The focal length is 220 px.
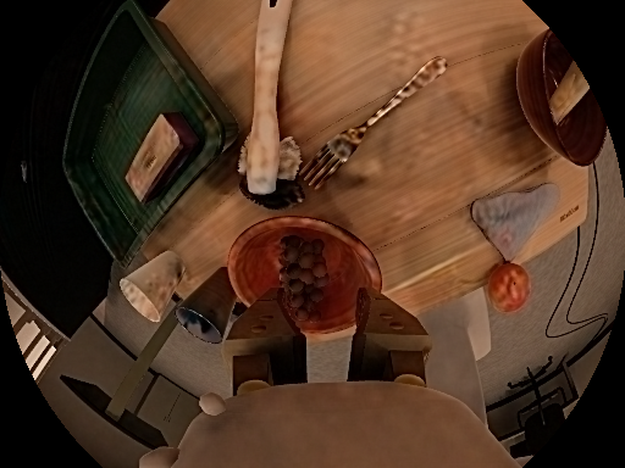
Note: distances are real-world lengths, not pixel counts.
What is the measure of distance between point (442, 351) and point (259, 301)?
49.0 cm

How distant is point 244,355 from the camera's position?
7.3cm

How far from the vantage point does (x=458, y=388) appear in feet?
0.973

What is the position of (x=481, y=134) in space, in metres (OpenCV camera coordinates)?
(0.181, -0.106, 0.164)

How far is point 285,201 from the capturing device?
0.219 meters

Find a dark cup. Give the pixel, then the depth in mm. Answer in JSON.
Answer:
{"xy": [202, 305], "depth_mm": 232}

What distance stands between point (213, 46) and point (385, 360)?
0.313m

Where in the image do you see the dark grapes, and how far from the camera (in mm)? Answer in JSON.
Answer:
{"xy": [292, 273], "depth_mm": 207}

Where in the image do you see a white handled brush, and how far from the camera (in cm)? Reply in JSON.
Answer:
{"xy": [266, 174], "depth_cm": 19.1}

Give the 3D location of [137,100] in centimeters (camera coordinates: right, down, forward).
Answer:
(-25.0, -19.1, 19.4)

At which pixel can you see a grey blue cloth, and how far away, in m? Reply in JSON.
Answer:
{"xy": [524, 212], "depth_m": 0.180}

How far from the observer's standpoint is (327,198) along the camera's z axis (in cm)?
23.5

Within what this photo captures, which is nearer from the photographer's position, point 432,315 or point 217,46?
point 217,46

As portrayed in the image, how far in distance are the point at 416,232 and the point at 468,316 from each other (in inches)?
17.78

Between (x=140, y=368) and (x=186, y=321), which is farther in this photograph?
(x=140, y=368)

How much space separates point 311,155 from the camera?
214 millimetres

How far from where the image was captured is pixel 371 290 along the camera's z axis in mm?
144

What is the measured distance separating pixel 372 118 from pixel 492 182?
16.0cm

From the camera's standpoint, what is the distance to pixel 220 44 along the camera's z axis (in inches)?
6.28

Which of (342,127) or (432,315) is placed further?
(432,315)

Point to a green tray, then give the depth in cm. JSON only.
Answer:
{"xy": [153, 68], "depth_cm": 17.0}

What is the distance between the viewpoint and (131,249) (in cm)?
24.0
